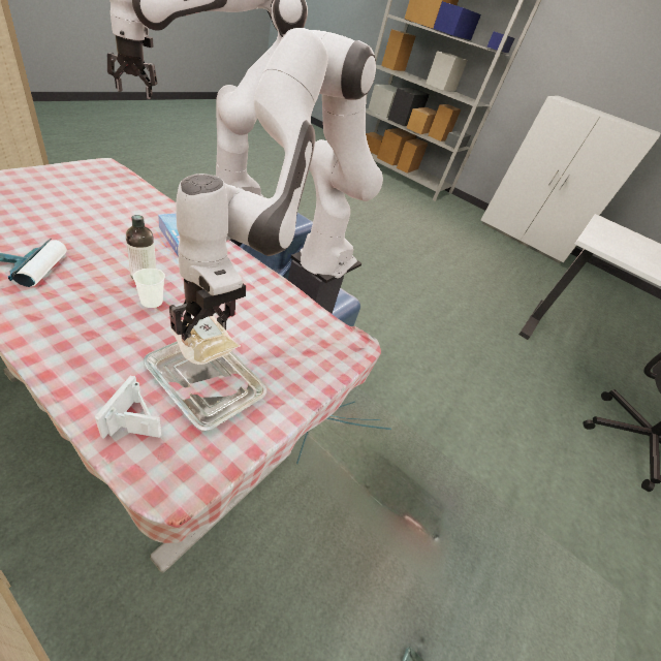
The white paper cup located at <148, 298> or the white triangular bracket located at <135, 421>: which one is farther away from the camera? Answer: The white paper cup.
What is the distance between the camera and the snack packet located at <200, 345>? Answer: 78.2 cm.
Depth ordering question: the dark brown bottle located at <138, 258> in front of the metal tray located at <209, 417> relative to the camera? Answer yes or no. Answer: No.
